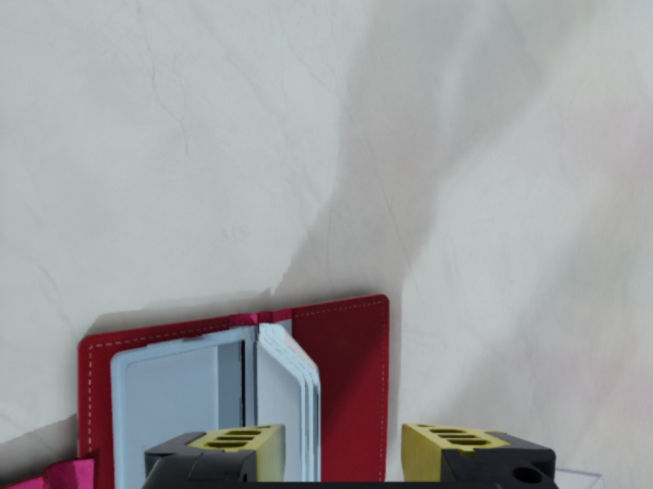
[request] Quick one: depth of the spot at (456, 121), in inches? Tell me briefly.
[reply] From the lens, the spot at (456, 121) is about 12.0 inches away.
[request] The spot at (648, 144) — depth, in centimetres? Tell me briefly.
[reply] From the lens, the spot at (648, 144) is about 47.6 centimetres away.
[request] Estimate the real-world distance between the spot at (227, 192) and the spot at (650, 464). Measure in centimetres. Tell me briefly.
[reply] Measured in 3D, the distance from the spot at (227, 192) to the spot at (650, 464) is 56.6 centimetres.
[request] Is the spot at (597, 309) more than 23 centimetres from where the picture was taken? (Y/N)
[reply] Y
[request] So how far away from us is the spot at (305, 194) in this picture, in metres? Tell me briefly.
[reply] The camera sees the spot at (305, 194) at a depth of 0.243 metres.
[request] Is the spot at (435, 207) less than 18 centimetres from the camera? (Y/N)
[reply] N
